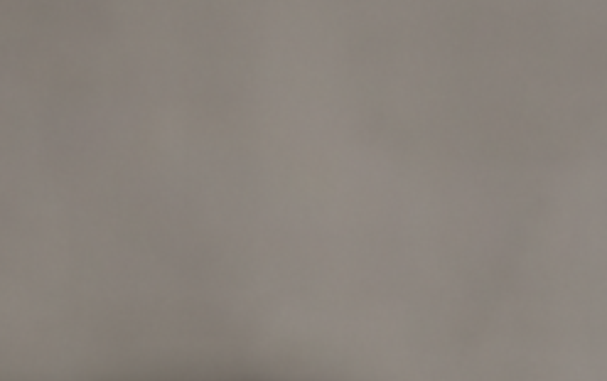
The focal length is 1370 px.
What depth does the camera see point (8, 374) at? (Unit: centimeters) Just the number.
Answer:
9.7
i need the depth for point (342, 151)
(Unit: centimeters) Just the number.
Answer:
9.2
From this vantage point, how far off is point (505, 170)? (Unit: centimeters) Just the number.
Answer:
9.4
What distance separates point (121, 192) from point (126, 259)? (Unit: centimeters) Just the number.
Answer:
0.5
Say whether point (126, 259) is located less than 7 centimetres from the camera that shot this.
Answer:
No.
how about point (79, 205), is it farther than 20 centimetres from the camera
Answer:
No.
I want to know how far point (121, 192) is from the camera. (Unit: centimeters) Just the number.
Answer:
9.2
